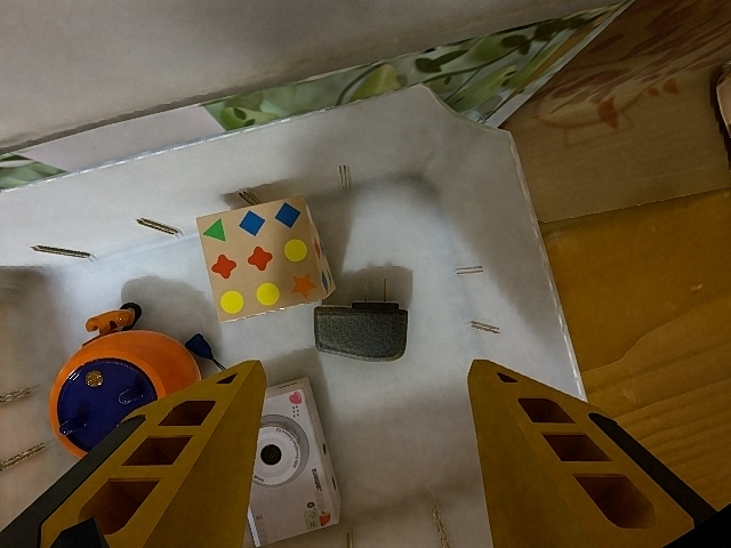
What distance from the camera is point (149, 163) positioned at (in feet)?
0.386

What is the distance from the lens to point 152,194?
0.466 ft

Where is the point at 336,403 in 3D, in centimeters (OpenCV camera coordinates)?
(-2.1, 9.3, 20.4)

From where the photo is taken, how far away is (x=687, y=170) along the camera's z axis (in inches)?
8.45

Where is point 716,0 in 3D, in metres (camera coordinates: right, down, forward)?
(0.158, -0.123, 0.128)

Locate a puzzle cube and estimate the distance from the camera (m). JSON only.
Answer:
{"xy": [242, 254], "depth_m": 0.147}

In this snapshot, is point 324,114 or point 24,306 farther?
point 24,306

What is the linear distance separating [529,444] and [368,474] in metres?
0.177

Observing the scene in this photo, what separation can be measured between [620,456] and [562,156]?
216 millimetres

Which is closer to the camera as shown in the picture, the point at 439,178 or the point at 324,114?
the point at 324,114

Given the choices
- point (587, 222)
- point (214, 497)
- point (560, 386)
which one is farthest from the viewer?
point (587, 222)

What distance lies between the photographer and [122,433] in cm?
6.9

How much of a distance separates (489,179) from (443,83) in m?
0.048

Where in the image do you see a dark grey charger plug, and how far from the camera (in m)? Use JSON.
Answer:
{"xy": [387, 343], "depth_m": 0.177}

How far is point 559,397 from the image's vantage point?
8.0 cm

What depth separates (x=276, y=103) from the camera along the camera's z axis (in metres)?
0.105

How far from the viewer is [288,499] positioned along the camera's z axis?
18.1 centimetres

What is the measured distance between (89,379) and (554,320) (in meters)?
0.243

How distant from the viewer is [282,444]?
0.177 metres
